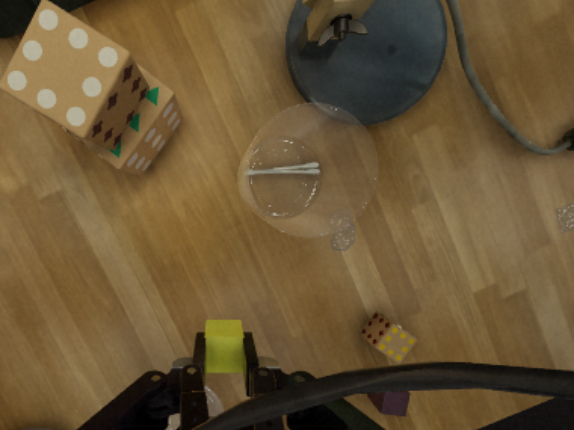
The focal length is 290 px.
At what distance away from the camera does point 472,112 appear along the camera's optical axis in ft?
1.119

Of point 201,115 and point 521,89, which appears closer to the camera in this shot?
point 201,115

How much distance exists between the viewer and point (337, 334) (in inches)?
12.73

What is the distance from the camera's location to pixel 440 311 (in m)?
0.352

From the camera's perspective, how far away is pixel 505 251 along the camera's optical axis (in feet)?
1.198

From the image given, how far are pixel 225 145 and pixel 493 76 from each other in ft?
0.874

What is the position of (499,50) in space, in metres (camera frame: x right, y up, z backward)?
(0.183, 0.157, -0.343)

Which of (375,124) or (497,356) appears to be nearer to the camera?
(375,124)

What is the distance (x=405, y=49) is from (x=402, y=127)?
69 mm

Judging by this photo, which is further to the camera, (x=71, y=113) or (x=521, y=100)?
(x=521, y=100)

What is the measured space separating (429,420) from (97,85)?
1.466ft

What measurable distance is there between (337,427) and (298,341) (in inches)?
7.39

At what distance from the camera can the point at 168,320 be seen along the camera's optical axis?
0.271m

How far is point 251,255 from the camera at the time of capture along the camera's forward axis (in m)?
0.290

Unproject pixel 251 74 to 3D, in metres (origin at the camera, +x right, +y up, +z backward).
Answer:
(-0.044, 0.135, -0.276)

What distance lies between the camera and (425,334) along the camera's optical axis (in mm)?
350

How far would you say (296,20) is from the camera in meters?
0.277

